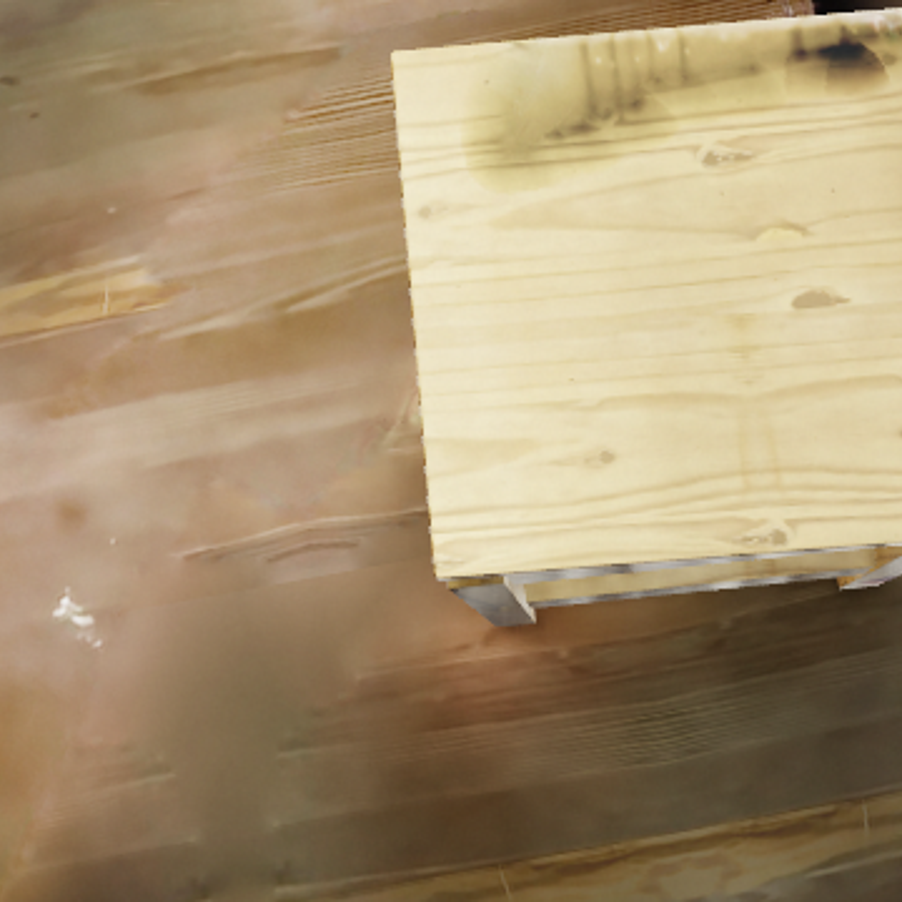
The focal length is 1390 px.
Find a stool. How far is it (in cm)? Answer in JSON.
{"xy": [687, 414], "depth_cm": 95.4}
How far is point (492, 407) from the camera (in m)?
0.960
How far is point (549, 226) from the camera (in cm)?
98.3
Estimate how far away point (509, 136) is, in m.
0.996
